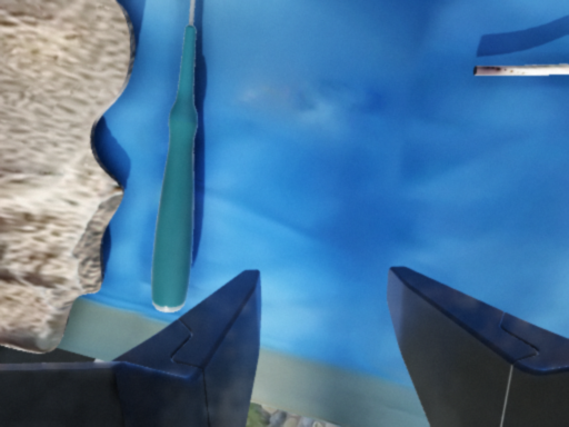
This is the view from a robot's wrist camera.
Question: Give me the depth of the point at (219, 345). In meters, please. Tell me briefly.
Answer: Its depth is about 0.066 m.

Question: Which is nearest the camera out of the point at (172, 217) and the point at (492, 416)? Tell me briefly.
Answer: The point at (492, 416) sits closer.

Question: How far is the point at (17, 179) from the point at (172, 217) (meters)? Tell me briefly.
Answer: roughly 0.060 m

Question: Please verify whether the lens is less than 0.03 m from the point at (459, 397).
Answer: no

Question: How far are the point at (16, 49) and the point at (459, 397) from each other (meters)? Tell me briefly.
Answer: About 0.168 m.

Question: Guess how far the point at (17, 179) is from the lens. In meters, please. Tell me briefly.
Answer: Maybe 0.158 m.

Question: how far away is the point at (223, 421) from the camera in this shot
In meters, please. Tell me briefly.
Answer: It's roughly 0.069 m from the lens.

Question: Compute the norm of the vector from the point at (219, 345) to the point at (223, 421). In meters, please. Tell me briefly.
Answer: Looks like 0.014 m.

